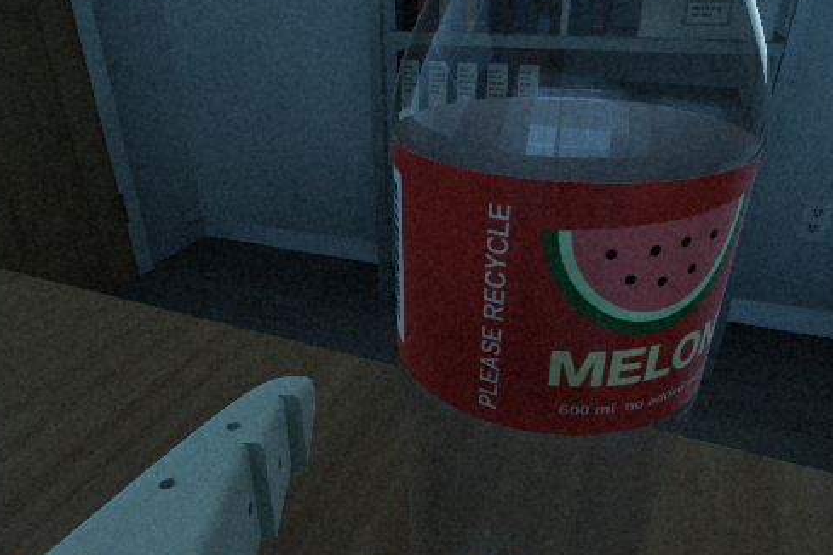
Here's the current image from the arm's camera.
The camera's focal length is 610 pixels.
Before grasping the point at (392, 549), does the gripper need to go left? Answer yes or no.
Yes
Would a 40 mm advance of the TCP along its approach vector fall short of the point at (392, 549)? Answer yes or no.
Yes
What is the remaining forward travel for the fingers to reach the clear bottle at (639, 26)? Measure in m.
The clear bottle at (639, 26) is 0.016 m ahead.
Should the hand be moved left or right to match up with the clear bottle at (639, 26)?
From what I can see, right.
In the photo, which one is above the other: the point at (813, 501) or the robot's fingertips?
In the photo, the robot's fingertips are above the point at (813, 501).
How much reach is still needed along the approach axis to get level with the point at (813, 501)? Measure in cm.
12.0 cm or so.
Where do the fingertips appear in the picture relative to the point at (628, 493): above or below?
The fingertips appear above the point at (628, 493) in the picture.
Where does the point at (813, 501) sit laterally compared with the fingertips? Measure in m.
Should be 0.164 m to the right.
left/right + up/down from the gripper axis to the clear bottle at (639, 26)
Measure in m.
Move 0.027 m to the right and 0.045 m up.
